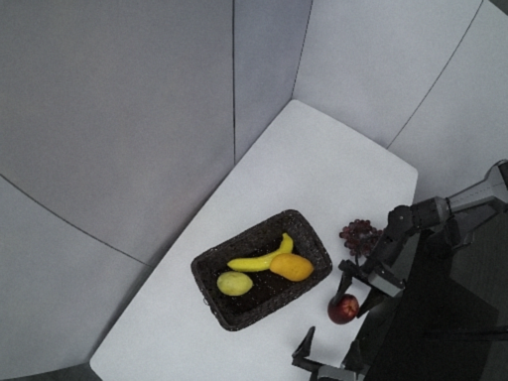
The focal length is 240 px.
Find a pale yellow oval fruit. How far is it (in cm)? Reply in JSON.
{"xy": [235, 280], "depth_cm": 51.6}
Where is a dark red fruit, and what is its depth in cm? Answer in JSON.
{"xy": [346, 309], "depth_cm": 41.9}
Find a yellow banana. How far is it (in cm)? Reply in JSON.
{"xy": [248, 263], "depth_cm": 56.0}
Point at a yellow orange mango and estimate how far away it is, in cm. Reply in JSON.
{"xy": [291, 264], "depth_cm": 53.1}
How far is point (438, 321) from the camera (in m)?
0.51
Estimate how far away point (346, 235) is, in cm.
60.7
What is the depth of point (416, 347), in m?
0.47
